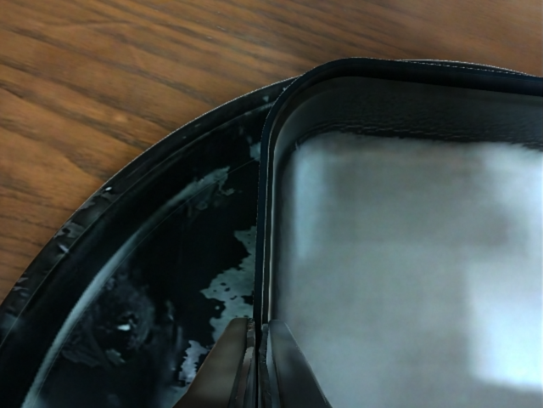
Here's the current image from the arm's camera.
What distance separates the surface at (146, 2) from the camera?
A) 56 centimeters
B) 20 centimeters
C) 34 centimeters
=> B)
What distance separates the surface at (499, 94) from the camera?
A) 19 centimeters
B) 11 centimeters
=> B)
What distance separates the surface at (289, 366) from the camera?
A) 3 centimeters
B) 7 centimeters
C) 5 centimeters
=> B)
What distance separates the surface at (247, 127) from the camera?
A) 18 centimeters
B) 30 centimeters
C) 11 centimeters
=> A)
